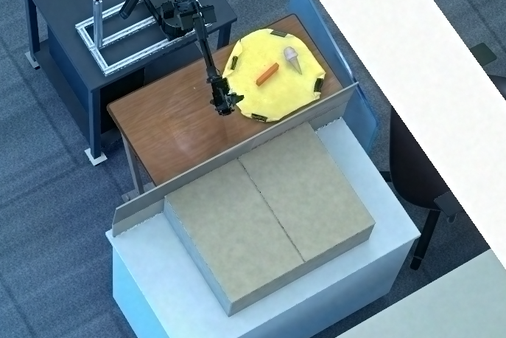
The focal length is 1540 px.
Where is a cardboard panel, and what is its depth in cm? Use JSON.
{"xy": [145, 201], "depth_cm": 443.5}
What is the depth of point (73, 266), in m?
5.166
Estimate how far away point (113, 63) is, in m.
4.755
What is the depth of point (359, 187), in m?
4.727
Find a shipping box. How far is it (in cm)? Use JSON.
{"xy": [285, 229], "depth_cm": 450.4}
